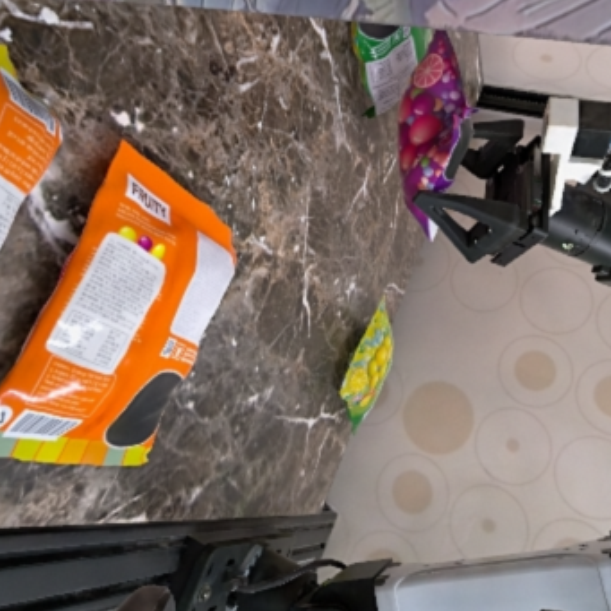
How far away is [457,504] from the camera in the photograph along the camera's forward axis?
0.840 meters

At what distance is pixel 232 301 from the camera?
46.5cm

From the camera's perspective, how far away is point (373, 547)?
86.3cm

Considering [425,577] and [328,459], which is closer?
[425,577]

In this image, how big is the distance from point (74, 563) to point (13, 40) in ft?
1.025

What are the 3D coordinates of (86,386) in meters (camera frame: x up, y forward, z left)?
(-0.038, 0.303, 0.106)

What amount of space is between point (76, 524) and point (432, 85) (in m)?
0.395

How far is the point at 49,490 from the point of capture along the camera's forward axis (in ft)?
1.177

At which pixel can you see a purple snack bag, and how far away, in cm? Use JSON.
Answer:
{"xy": [438, 153], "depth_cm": 43.8}

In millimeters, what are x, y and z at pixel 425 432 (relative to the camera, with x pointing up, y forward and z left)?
(-184, 883, -182)

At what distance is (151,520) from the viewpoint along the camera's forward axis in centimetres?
46.2

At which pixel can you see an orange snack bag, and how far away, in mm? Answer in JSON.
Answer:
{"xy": [137, 242], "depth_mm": 306}

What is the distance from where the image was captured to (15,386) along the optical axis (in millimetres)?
279

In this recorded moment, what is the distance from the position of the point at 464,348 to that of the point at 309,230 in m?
0.451

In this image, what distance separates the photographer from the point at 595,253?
482mm

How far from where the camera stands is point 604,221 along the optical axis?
469 mm

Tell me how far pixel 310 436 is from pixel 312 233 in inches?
10.47
